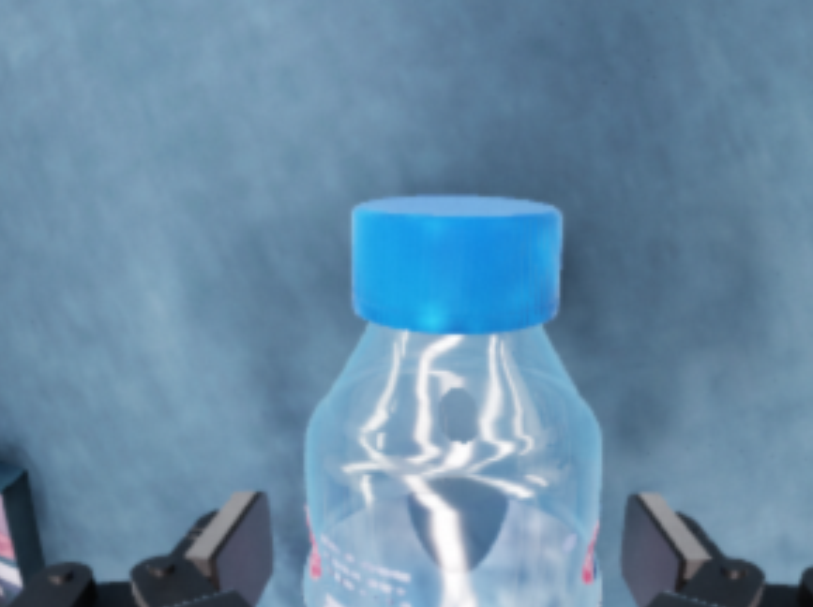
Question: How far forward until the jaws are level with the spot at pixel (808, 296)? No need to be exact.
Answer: 0.01 meters

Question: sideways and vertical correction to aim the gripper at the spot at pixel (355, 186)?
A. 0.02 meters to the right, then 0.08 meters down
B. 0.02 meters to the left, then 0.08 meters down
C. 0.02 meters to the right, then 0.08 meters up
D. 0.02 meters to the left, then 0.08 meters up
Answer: D

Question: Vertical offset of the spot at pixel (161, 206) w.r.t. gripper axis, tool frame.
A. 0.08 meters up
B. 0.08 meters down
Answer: A

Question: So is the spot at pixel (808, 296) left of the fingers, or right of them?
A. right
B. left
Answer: A

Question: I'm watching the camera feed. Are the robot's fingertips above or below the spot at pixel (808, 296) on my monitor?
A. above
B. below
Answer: B

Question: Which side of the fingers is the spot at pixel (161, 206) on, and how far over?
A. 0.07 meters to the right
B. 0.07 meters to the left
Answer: B

